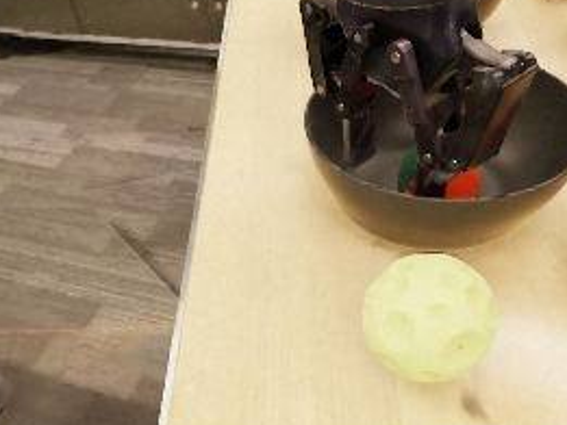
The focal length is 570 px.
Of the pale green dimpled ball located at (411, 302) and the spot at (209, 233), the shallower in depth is the pale green dimpled ball located at (411, 302).
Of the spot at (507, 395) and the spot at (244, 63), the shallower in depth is the spot at (507, 395).
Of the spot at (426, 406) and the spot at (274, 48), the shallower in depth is the spot at (426, 406).
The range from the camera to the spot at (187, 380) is 308 mm.
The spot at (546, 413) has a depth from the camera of 281 mm.
